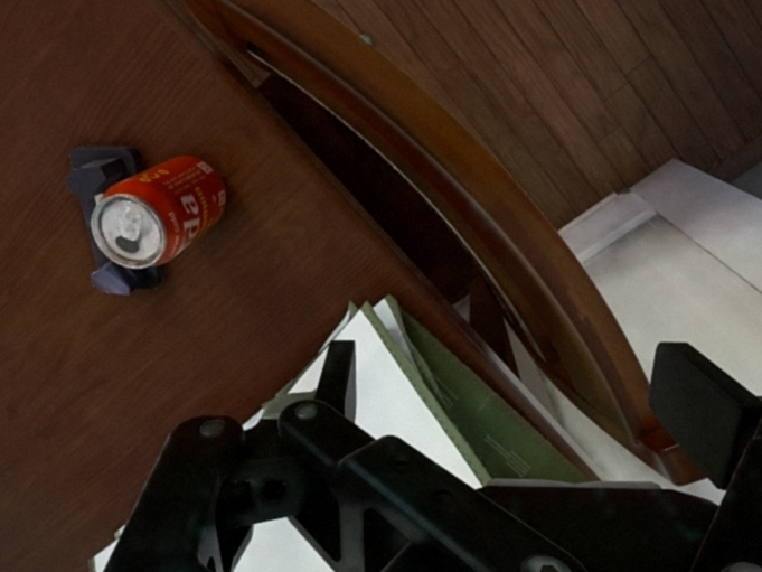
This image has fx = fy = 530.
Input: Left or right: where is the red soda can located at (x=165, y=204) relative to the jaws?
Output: left
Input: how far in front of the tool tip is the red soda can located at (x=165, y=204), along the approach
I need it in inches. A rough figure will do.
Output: around 9 inches
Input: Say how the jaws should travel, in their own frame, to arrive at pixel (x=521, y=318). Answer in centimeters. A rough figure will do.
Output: right 8 centimeters, down 10 centimeters, forward 27 centimeters
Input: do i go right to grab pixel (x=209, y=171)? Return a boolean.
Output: false
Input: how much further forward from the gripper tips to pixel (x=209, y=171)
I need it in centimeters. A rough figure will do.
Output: around 31 centimeters
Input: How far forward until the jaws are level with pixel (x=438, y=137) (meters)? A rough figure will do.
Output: around 0.14 meters
